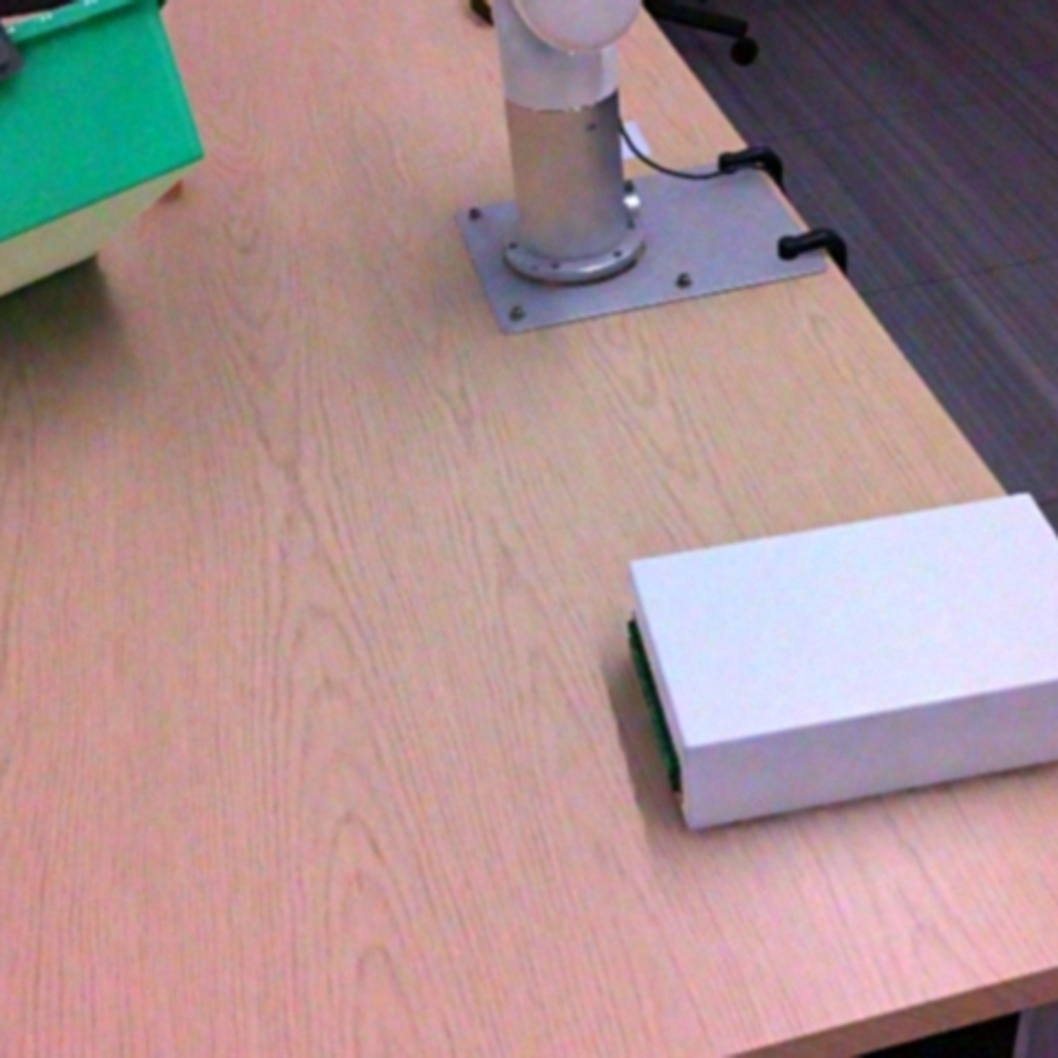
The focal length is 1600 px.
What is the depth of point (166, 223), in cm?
152.7
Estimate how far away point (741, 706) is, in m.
0.893
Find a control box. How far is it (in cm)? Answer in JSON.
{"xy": [816, 655], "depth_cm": 91.9}
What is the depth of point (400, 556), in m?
1.129
